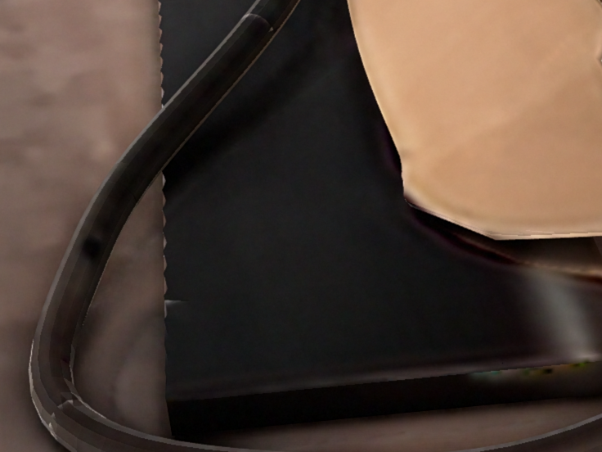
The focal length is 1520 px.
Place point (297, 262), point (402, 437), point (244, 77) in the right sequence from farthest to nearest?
1. point (244, 77)
2. point (297, 262)
3. point (402, 437)

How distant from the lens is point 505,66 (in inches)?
9.38

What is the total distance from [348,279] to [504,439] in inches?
1.36

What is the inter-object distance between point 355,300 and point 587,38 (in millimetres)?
53

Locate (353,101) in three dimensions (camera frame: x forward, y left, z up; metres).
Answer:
(0.265, -0.009, 0.022)

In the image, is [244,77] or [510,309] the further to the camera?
[244,77]

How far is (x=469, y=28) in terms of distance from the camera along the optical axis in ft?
0.81

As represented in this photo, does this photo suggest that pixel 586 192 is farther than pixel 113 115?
No

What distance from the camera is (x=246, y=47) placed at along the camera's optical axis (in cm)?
26.5

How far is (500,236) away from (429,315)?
1.7cm

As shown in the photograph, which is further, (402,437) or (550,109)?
(550,109)

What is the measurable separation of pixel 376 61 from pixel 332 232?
3.9 cm

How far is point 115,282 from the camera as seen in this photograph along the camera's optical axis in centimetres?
24.2

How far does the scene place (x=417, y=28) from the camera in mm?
257

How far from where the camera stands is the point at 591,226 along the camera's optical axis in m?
0.22

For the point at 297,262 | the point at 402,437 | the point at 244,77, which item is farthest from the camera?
the point at 244,77

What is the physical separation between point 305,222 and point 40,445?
0.179 ft

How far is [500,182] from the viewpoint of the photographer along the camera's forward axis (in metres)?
0.23

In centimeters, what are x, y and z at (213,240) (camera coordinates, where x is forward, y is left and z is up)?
(23.6, 1.4, -0.2)

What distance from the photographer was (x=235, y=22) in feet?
0.95

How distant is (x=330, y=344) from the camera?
0.21 metres

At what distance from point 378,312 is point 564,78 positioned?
4.7cm

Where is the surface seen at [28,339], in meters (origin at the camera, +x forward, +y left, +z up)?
(0.232, 0.042, -0.017)
